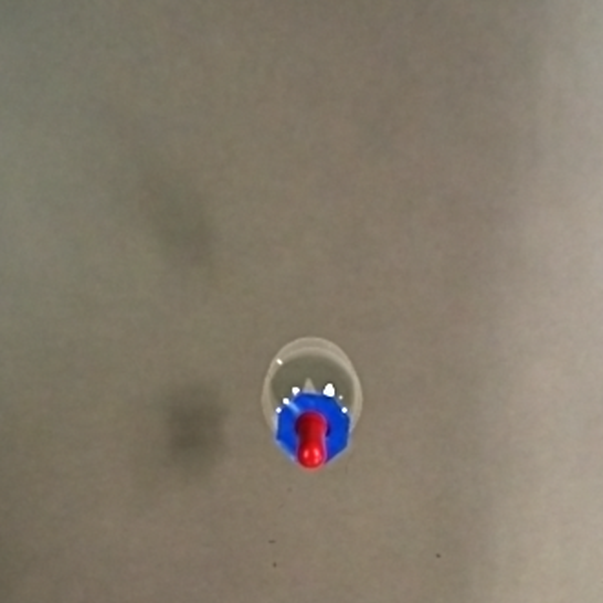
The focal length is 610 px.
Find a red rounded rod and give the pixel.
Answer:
(307, 439)

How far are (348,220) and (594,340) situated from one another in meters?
0.179

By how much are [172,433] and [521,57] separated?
0.315 meters

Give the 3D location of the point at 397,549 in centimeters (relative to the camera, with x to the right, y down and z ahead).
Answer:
(6.9, 17.8, 41.2)

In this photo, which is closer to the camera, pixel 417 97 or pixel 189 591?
pixel 417 97

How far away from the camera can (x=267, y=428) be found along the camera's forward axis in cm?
40.1

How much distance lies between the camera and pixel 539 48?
373mm

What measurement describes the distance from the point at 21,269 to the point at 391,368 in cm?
24.3

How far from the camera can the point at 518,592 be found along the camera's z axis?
41.6cm

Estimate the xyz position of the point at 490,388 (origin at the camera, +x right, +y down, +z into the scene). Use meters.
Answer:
(0.126, 0.060, 0.397)

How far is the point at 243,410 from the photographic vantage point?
1.311 ft

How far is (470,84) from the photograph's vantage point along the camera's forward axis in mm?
375

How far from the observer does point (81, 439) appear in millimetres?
403

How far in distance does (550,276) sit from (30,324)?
33.3 cm

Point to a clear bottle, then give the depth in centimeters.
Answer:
(324, 390), 32.1 centimeters

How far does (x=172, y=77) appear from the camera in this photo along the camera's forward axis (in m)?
0.375

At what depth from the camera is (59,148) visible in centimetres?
38.0

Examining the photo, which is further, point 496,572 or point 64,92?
point 496,572
